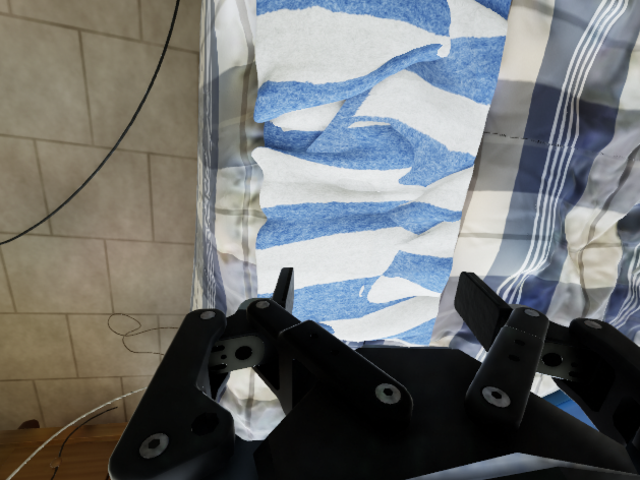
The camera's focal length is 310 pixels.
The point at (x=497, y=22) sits 35 cm from the camera.
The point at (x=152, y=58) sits 90 cm from the camera.
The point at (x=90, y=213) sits 101 cm from the camera.
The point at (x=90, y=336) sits 115 cm from the camera.
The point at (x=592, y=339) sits 10 cm from the camera.
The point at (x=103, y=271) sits 108 cm from the camera.
